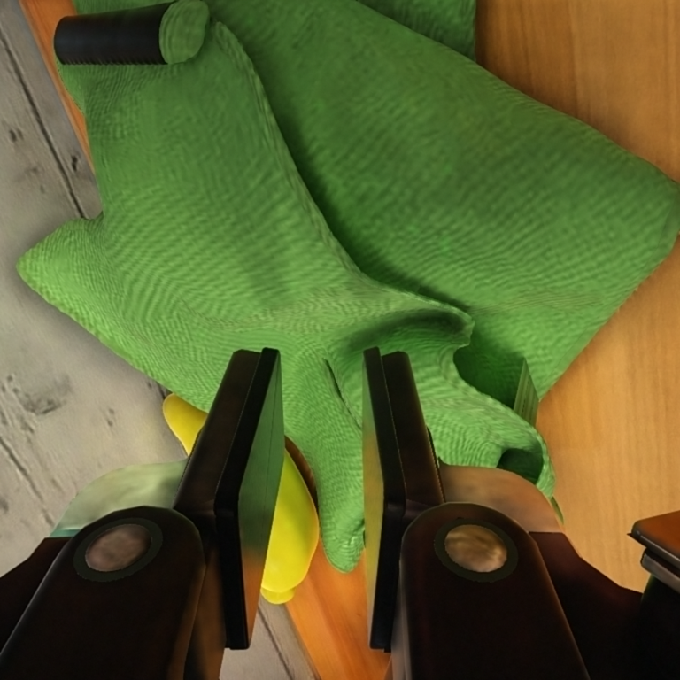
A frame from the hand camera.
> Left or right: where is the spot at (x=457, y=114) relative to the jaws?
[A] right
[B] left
[A] right
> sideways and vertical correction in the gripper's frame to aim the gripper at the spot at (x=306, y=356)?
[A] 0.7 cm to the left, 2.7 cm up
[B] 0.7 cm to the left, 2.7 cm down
[B] 0.7 cm to the left, 2.7 cm down
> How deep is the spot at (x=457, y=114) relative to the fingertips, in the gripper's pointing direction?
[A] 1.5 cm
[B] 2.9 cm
[B] 2.9 cm
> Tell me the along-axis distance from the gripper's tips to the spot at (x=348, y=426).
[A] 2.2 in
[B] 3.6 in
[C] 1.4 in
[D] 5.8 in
[A] 2.2 in
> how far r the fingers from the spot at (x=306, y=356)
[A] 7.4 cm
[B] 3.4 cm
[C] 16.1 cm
[A] 7.4 cm
